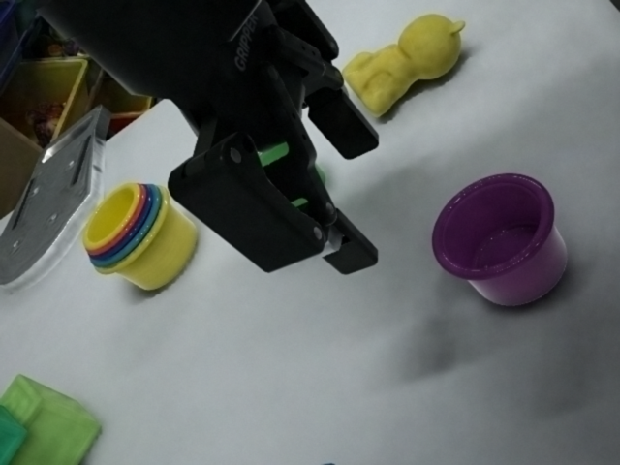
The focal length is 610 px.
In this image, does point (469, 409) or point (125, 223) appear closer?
point (469, 409)

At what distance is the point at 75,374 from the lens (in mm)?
513

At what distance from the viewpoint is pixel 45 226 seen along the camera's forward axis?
699 mm

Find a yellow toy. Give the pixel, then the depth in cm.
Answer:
(429, 48), 41.2 cm

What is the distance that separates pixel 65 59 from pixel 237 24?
1499mm

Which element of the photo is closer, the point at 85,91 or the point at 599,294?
the point at 599,294

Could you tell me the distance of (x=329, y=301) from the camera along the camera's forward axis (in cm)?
37.8

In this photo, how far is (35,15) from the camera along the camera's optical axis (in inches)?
61.05

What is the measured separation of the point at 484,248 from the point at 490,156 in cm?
7.0

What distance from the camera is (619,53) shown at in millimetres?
349

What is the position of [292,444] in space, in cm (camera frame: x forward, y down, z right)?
(33.4, 11.6, -1.0)

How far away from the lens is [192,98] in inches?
8.61

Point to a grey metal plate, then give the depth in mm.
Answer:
(57, 211), 701 mm

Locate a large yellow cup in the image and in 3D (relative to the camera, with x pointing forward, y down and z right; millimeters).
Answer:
(167,240), at (486, 7, -114)

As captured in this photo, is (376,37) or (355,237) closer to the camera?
(355,237)

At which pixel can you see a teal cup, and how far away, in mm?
(157,198), 486 mm

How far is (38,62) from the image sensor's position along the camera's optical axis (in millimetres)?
1529

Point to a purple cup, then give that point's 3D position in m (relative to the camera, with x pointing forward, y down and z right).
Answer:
(535, 259), at (0.272, 0.012, 0.100)

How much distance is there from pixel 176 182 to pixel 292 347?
0.628 feet

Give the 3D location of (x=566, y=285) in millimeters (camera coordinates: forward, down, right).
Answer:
(288, 25, 121)

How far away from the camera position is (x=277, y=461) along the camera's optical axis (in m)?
0.33

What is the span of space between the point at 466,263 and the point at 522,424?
0.278 ft

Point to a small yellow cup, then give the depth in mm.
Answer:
(101, 228), 514 mm
